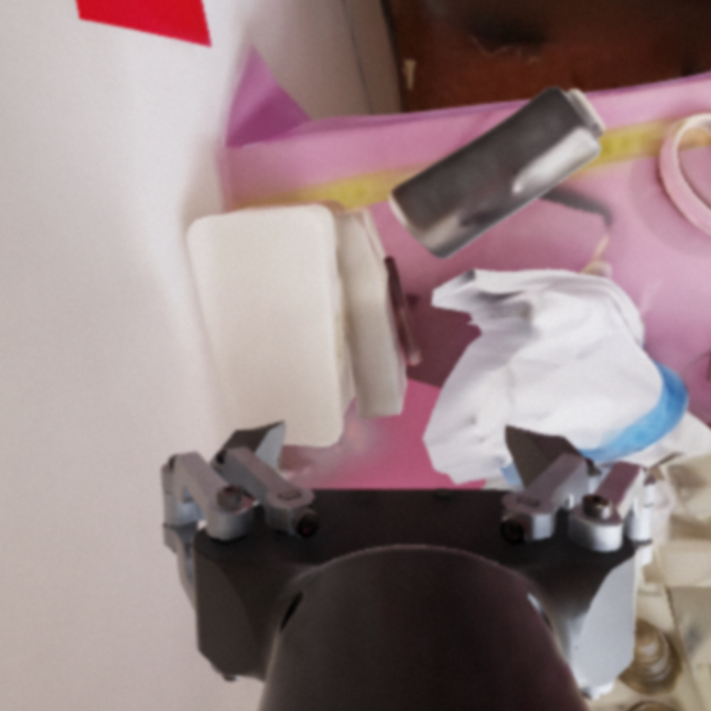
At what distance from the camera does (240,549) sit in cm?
11.6

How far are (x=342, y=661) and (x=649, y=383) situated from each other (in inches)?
10.13

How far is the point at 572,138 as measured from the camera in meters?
0.266

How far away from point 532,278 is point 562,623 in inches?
9.02

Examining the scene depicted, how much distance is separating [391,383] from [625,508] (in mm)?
218

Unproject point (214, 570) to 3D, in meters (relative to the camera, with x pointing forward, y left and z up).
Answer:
(0.112, 0.029, -0.042)

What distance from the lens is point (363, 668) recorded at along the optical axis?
68 millimetres

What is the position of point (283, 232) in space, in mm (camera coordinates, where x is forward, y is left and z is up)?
(287, 39, 67)

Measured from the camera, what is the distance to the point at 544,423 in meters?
0.273

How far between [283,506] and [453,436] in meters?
0.186

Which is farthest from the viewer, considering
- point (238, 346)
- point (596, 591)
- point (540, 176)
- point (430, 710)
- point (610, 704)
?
point (238, 346)

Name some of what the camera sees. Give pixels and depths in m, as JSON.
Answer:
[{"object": "blue strip", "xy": [677, 391], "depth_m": 0.291}, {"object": "crumpled white cloth", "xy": [564, 321], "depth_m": 0.273}]

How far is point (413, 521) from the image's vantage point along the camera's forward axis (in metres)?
0.127

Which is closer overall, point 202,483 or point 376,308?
point 202,483

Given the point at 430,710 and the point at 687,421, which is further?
the point at 687,421

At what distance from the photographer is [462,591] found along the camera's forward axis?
0.267ft

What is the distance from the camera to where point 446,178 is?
285 millimetres

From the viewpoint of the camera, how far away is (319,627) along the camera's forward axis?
0.080m
